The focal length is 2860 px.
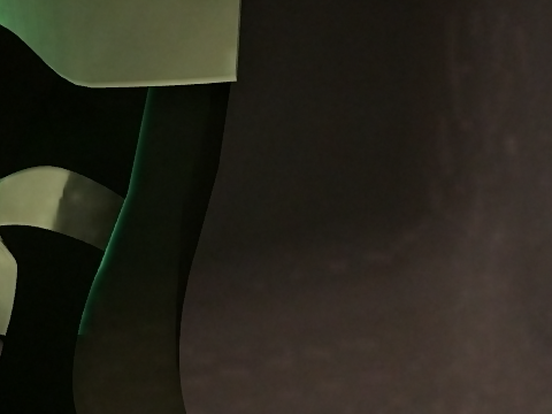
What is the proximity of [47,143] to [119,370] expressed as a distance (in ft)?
0.605

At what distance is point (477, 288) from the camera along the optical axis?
52.7 cm

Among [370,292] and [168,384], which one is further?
[168,384]

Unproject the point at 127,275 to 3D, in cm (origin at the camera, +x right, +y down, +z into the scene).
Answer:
(-3.0, 1.4, 57.3)

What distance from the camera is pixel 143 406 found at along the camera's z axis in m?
0.576

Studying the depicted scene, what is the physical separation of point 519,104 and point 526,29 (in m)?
0.016

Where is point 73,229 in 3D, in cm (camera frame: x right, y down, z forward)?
(-4.3, 0.5, 61.0)

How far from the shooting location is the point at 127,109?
29.69 inches

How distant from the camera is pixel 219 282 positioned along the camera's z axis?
0.553 meters

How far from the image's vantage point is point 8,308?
24.88 inches

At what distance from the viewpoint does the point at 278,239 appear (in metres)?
0.546

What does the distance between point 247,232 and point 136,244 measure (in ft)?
0.105

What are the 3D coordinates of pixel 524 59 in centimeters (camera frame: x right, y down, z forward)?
(4.7, -2.8, 54.0)

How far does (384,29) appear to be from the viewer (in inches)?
21.59

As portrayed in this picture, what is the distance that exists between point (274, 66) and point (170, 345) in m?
0.059

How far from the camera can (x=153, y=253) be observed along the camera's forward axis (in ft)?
1.869

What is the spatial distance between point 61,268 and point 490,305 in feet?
0.754

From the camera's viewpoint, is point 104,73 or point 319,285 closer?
point 319,285

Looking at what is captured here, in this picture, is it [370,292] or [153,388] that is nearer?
[370,292]

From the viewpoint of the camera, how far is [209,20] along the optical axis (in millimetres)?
572
